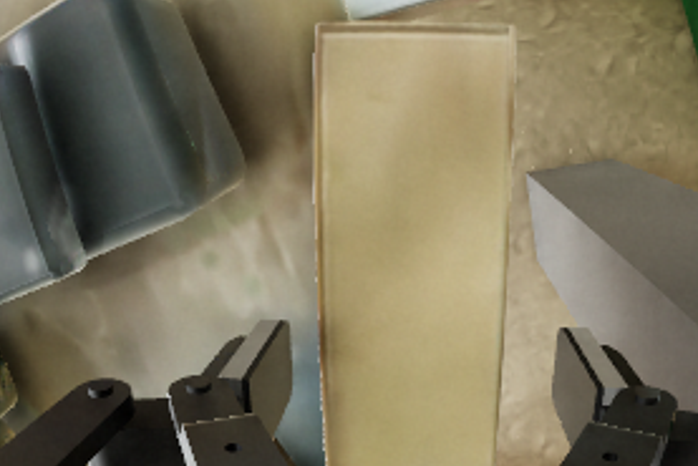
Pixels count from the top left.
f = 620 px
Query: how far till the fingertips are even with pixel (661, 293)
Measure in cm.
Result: 21.0 cm along the approach axis.
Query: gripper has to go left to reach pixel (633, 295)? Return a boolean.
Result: False
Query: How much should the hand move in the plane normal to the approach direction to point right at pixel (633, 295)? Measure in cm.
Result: It's 15.3 cm right and 7.8 cm down in the gripper's frame.
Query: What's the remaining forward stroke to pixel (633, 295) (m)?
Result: Roughly 0.273 m.
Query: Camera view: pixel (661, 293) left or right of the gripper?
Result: Right, that's it.
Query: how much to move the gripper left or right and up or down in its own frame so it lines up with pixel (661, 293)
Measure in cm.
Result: In the gripper's own frame, pointing the fingers straight at pixel (661, 293) calls for a shift of 14.9 cm right and 5.6 cm down.
